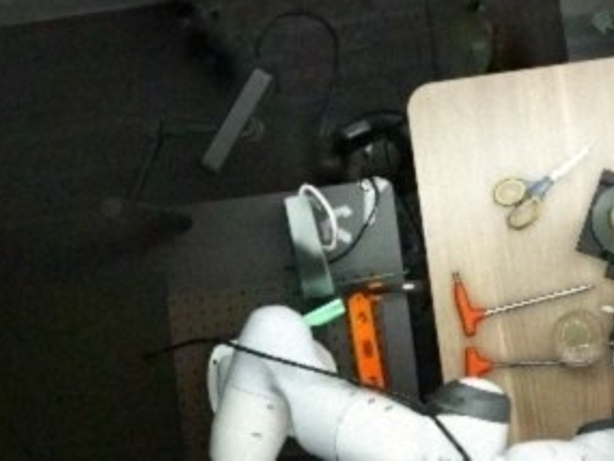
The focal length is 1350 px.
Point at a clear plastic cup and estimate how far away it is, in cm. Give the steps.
Pixel: (584, 330)
Opposite edges: (569, 310), (587, 363)
Size in the image = √((587 − 569)² + (363 − 310)²) = 56 px
Real size ≈ 9.5 cm
Depth = focal length × real size / size in the image = 1350 × 9.5 / 56 = 229.0 cm
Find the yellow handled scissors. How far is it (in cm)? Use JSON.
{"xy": [537, 190], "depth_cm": 241.3}
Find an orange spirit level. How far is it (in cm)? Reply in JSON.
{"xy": [369, 341], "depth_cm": 234.2}
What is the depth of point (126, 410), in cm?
230.3
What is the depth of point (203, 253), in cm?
242.1
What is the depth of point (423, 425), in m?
1.839
